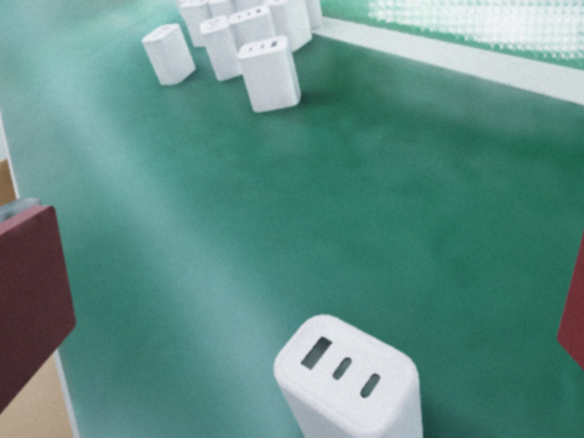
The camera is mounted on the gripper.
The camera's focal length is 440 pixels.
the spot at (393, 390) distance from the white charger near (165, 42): 44 cm
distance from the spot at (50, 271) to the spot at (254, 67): 32 cm
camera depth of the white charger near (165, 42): 46 cm
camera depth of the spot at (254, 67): 36 cm
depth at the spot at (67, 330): 8 cm
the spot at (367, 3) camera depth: 54 cm
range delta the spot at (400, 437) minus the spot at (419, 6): -37 cm
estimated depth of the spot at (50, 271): 7 cm
